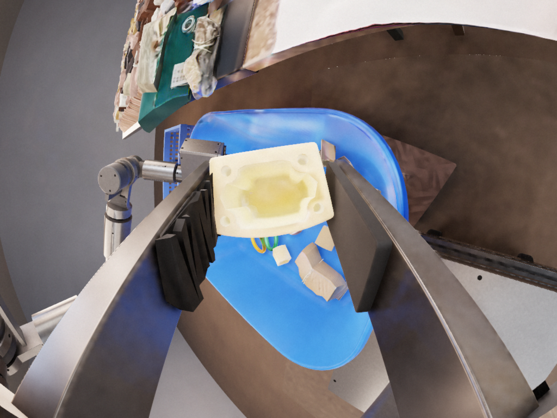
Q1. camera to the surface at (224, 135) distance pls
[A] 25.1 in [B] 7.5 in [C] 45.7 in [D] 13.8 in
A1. [A]

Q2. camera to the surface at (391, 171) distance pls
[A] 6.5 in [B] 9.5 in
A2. [B]

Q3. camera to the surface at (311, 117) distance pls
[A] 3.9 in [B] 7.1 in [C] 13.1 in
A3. [C]

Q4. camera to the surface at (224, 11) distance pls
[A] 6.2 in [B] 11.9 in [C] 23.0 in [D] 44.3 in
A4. [B]

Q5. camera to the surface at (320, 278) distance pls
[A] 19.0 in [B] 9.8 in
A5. [A]

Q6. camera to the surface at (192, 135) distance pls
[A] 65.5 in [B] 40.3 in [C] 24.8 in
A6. [C]

